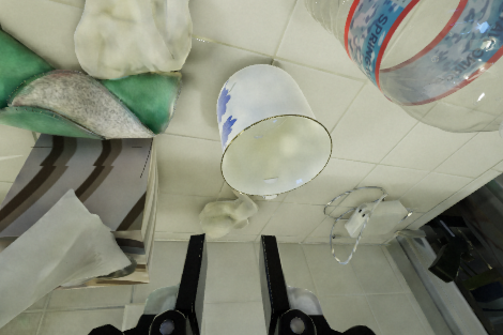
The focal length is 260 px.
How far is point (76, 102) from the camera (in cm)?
23.2
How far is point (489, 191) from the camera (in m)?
1.174
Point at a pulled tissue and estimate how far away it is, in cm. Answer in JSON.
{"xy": [65, 232], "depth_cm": 16.7}
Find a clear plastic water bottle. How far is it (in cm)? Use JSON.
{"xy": [436, 16], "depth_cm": 9.6}
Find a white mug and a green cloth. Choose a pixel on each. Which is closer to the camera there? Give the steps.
White mug: at (264, 112), depth ≈ 18.6 cm
Green cloth: at (2, 95), depth ≈ 22.6 cm
Depths: 18.6 < 22.6
Closer: white mug
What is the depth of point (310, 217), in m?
0.490
